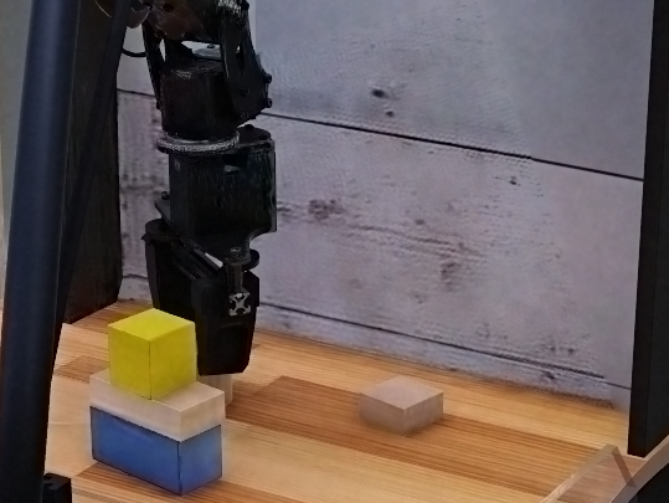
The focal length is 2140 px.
> Estimate how far from the lens the yellow block at <153, 362> is. Report lengths in millimeters.
954 millimeters.
> the depth at the surface at <242, 234>, in millimeters?
1026 millimeters.
> Depth ordering question: the surface at <538, 10> in front of the surface at <63, 250> relative to the camera? Reply YES or NO.
NO.
